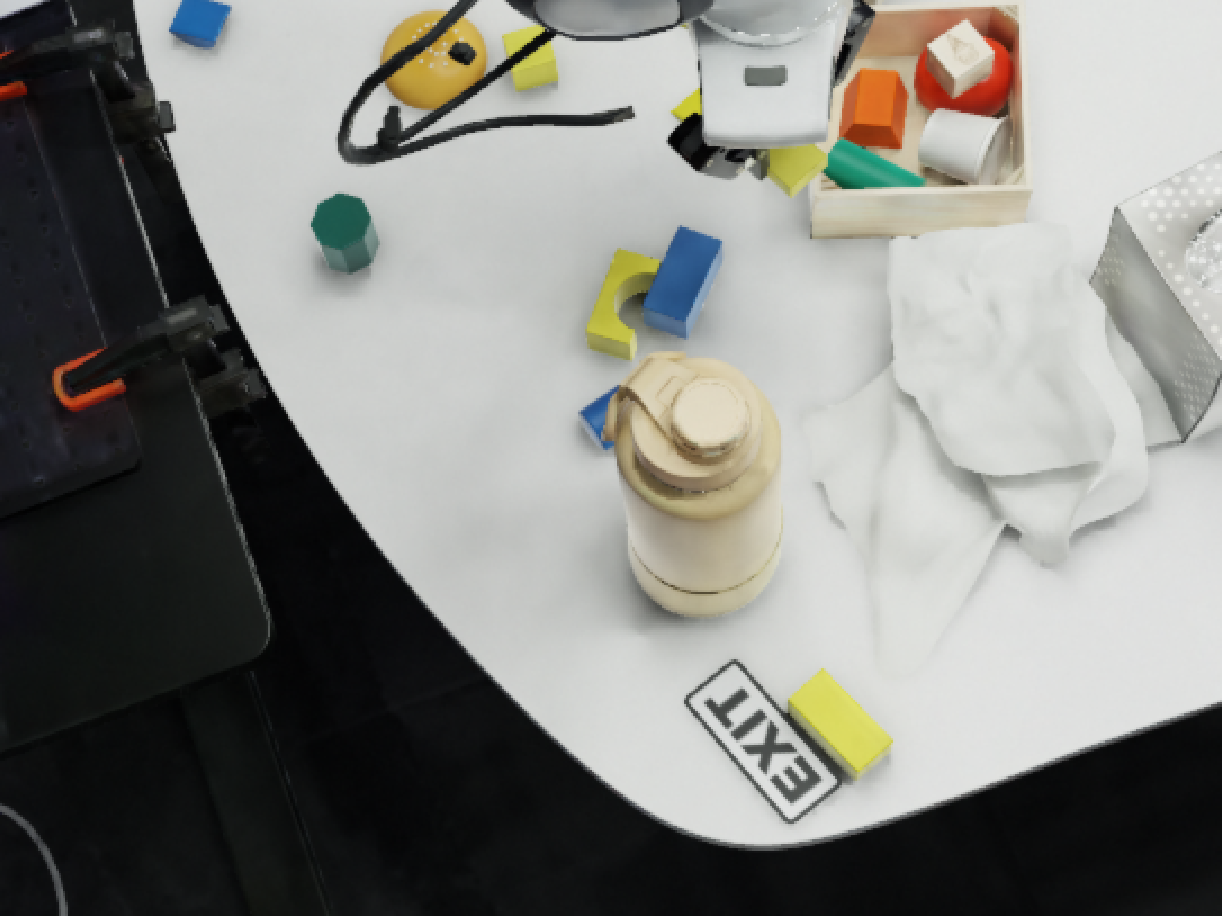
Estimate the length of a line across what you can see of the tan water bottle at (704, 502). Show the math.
True size ≈ 8.7 cm
Opposite edges: (625, 513), (780, 492)
Size in the image = sqrt((780 - 625)^2 + (513 - 492)^2) = 156 px
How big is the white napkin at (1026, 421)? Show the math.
True size ≈ 20.1 cm
Opposite edges: (961, 227), (1068, 543)
Size in the image = sqrt((1068 - 961)^2 + (543 - 227)^2) = 334 px
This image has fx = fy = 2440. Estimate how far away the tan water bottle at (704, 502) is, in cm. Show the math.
Depth = focal length * true size / size in the image = 2440 * 8.7 / 156 = 136.1 cm
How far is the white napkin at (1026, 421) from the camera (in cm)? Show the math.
Depth = focal length * true size / size in the image = 2440 * 20.1 / 334 = 146.8 cm
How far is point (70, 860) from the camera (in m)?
2.240
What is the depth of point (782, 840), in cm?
144.7
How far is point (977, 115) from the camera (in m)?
1.526
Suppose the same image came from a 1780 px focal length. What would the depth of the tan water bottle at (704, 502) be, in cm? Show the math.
Depth = focal length * true size / size in the image = 1780 * 8.7 / 156 = 99.3 cm
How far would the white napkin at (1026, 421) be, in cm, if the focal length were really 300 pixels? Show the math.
Depth = focal length * true size / size in the image = 300 * 20.1 / 334 = 18.1 cm
